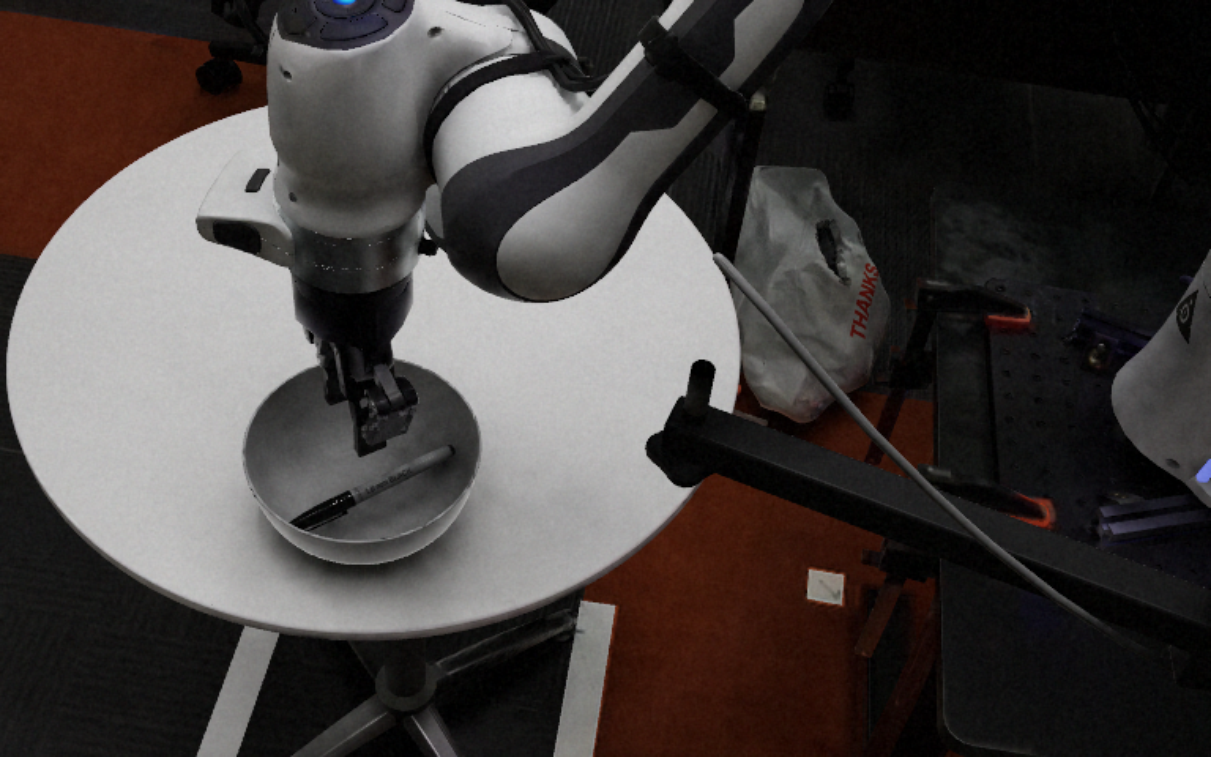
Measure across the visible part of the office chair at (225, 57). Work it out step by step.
Physical span ≈ 9.4 cm
Edges: (212, 40), (242, 81)
Span in the image = sqrt((242 - 212)^2 + (81 - 40)^2) = 51 px
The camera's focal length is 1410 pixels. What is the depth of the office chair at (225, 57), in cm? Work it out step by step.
Depth = focal length * physical span / span in the image = 1410 * 9.4 / 51 = 259.9 cm
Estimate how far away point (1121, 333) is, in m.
1.182
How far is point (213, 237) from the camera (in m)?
0.828
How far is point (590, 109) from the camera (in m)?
0.692
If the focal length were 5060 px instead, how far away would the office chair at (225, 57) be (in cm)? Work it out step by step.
Depth = focal length * physical span / span in the image = 5060 * 9.4 / 51 = 932.6 cm
